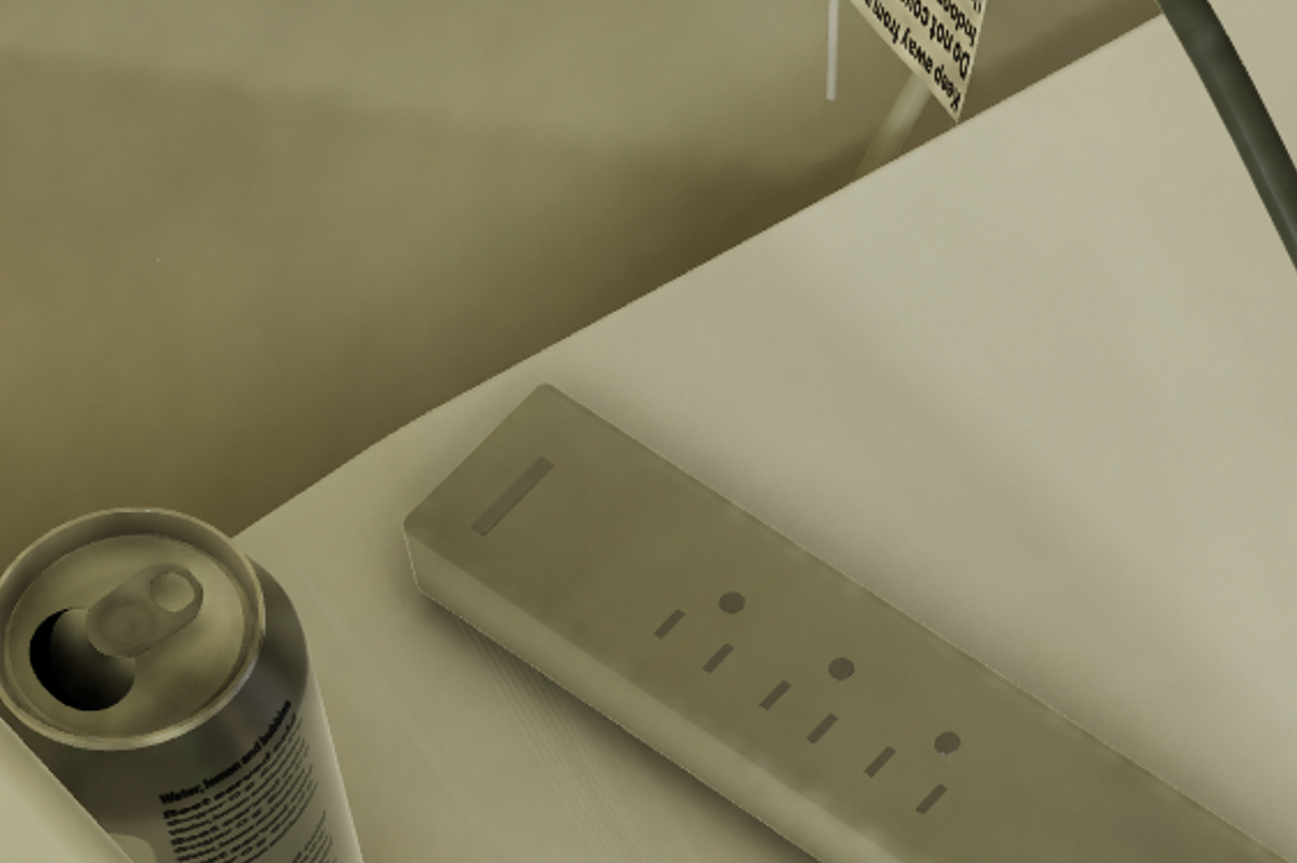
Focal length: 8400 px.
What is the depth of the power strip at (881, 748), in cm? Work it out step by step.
True size ≈ 5.1 cm
Endpoints: (810, 855), (952, 644)
Size in pixels = √((952 - 810)² + (855 - 644)²) = 254 px
Distance = focal length · true size / size in pixels = 8400 · 5.1 / 254 = 168.7 cm
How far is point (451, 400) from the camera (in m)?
1.771
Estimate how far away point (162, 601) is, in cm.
159.9
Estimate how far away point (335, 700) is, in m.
1.729
